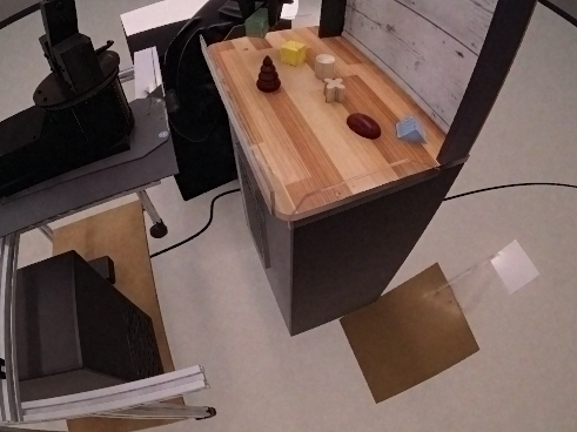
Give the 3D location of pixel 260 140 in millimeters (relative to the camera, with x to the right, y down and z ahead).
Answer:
(-33, -88, 374)

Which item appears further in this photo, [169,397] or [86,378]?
[86,378]

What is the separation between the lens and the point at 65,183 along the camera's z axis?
30.7 centimetres

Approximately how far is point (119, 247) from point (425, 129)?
687 mm

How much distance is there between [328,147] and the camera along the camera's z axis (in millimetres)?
368

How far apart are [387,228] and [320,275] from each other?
0.402 feet

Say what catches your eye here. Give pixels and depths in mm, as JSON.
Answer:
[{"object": "brown toy tree", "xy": [269, 83], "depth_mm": 416}, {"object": "blue-grey block", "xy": [403, 132], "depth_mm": 373}, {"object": "dark red egg", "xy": [367, 123], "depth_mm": 371}, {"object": "pale wooden cylinder", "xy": [322, 71], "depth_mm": 432}, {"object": "yellow block", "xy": [297, 49], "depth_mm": 447}]

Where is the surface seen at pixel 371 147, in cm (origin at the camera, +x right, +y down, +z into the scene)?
(9.7, -8.0, 36.9)

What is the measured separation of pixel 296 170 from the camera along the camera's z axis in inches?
13.67

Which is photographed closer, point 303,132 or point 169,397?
point 169,397

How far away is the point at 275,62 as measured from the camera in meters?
0.476

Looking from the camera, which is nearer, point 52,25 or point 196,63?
point 52,25

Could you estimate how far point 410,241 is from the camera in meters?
0.526

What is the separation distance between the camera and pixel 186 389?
0.757 ft

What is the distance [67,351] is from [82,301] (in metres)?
0.071

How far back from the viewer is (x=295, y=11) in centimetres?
71.9

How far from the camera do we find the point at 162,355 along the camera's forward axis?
57.3 cm

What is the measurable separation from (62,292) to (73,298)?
0.020m
